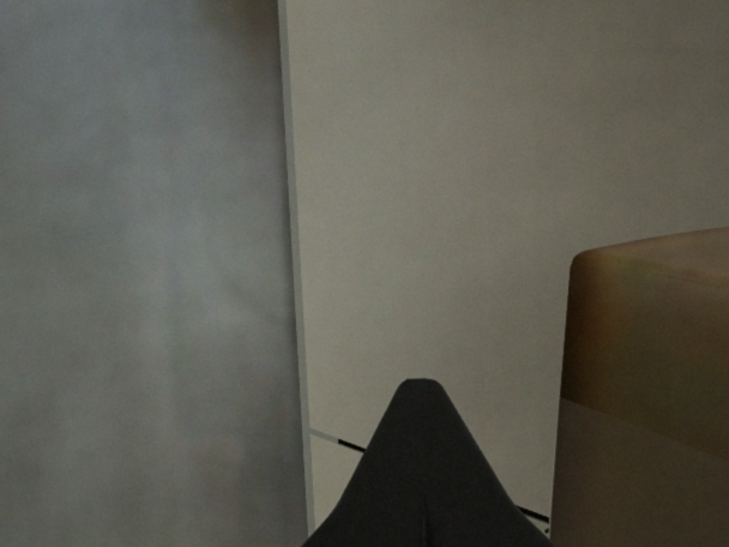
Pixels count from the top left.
I'd like the distance from the camera to pixel (x=496, y=514). Answer in millimetres.
Answer:
Around 77 millimeters.
Distance of pixel (x=595, y=62) from the lens in millimetres?
Answer:
Around 294 millimeters.
Which one is closer to the lens, pixel (x=496, y=486) or pixel (x=457, y=200), in this image?
Answer:
Pixel (x=496, y=486).
Which is more close to camera, pixel (x=495, y=108) or pixel (x=350, y=268)?
Answer:
Pixel (x=495, y=108).
